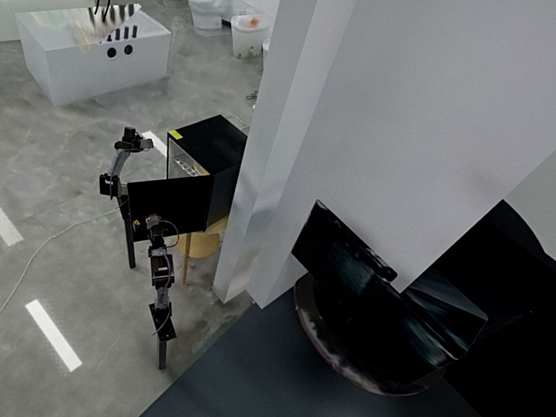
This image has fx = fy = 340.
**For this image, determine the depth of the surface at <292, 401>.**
roughly 2.30 m

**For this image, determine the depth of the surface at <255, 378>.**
roughly 2.34 m

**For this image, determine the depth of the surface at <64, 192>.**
roughly 2.92 m

